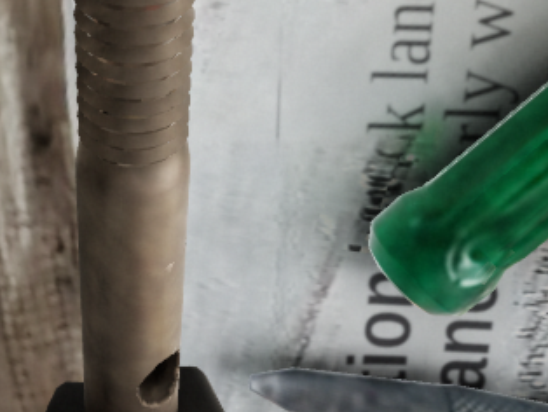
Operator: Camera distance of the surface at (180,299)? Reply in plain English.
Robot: Estimated at 76 millimetres.
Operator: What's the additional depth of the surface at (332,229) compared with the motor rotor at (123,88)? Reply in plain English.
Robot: by 107 millimetres
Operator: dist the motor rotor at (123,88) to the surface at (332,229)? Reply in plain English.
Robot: Straight line: 109 millimetres.
